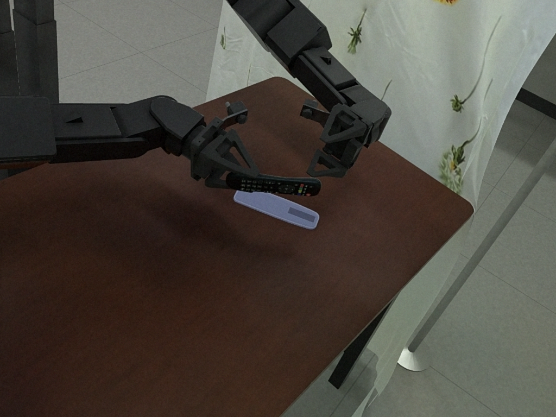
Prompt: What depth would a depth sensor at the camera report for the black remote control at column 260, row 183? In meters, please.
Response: 0.827 m

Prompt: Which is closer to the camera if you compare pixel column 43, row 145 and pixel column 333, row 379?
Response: pixel column 43, row 145

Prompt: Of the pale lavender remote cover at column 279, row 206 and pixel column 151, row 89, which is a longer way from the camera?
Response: pixel column 151, row 89

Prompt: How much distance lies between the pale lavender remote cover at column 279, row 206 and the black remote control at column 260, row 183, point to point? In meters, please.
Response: 0.198 m

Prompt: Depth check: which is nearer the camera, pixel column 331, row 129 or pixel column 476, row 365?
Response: pixel column 331, row 129

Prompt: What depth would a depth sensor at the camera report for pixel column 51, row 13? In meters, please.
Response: 1.082 m

